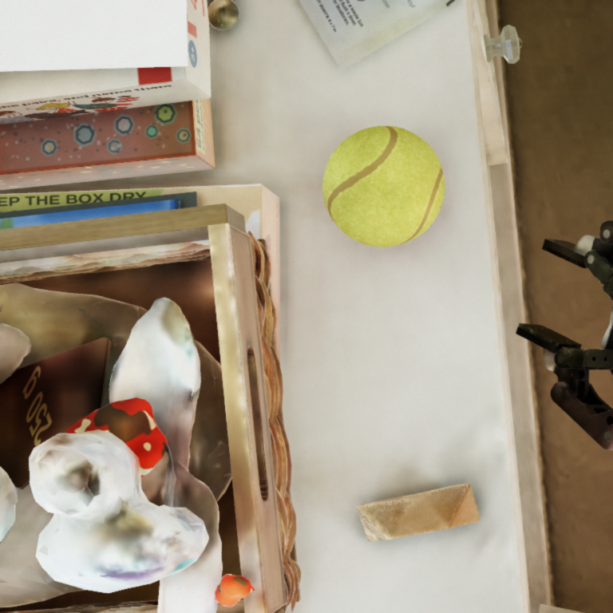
Of the two, the point at (504, 520) and the point at (191, 497), which is closest to the camera?
[1] the point at (504, 520)
[2] the point at (191, 497)
-> [2]
Of the two, the yellow green ball at (385, 200) and the point at (535, 29), which is closest to the camera?
[1] the point at (535, 29)
[2] the yellow green ball at (385, 200)
-> [2]
Of the two, the point at (346, 54) and the point at (186, 235), which is closest to the camera?
[1] the point at (346, 54)
[2] the point at (186, 235)
-> [2]
